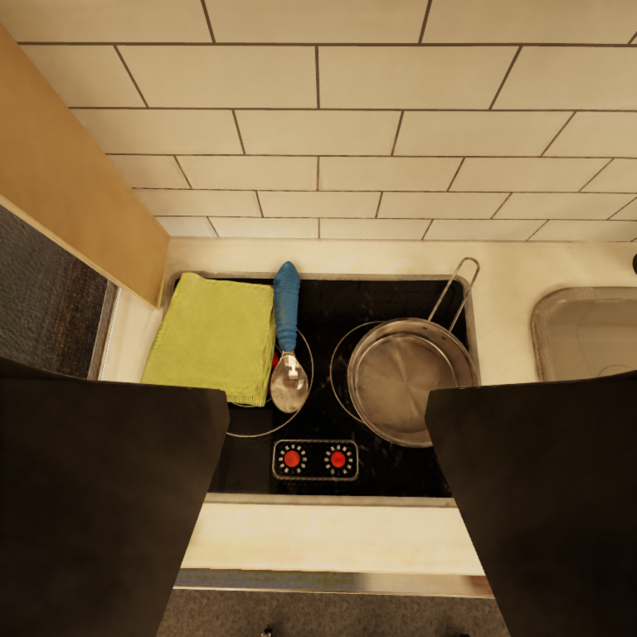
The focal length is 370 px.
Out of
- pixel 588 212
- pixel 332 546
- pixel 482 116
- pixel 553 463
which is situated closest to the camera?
pixel 553 463

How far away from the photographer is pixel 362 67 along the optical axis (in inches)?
7.24

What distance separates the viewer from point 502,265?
33.6cm

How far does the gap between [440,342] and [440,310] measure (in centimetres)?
3.2

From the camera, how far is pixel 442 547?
0.884 feet

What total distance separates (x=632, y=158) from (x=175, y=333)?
352 mm

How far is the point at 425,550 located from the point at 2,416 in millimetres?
305

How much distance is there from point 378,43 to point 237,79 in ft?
0.240

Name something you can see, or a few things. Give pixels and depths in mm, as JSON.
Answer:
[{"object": "silver metal pot", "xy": [402, 370], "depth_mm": 304}]

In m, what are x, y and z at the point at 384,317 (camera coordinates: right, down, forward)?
(0.057, -0.001, 0.318)

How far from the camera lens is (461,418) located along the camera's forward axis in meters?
0.083

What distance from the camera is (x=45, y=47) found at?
0.581ft

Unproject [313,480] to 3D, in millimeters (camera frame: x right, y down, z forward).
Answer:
(-4, 124, 280)

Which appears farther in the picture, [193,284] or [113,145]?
[193,284]

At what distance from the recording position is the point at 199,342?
0.306m

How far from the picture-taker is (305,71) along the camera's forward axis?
18.6 centimetres

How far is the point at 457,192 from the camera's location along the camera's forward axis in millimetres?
276

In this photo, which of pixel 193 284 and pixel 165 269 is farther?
pixel 165 269
